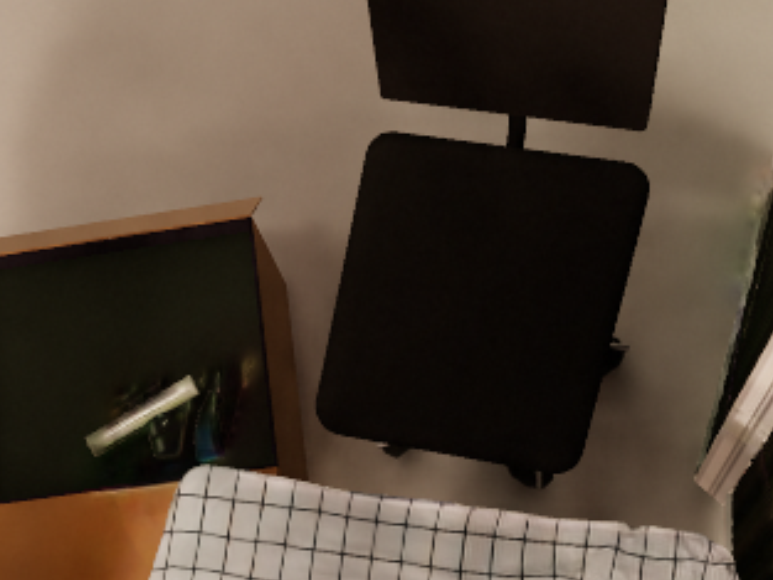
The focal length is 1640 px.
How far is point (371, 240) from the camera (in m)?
2.44
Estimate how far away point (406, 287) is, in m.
2.41
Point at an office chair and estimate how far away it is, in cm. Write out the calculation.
Position in the image: (502, 364)
Edges: (358, 185), (644, 213)
Span in pixels = sqrt((644 - 358)^2 + (213 - 185)^2) = 287 px
True span ≈ 42.2 cm
Depth = focal length * true span / span in pixels = 1640 * 42.2 / 287 = 241.1 cm
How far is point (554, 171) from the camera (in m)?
2.43
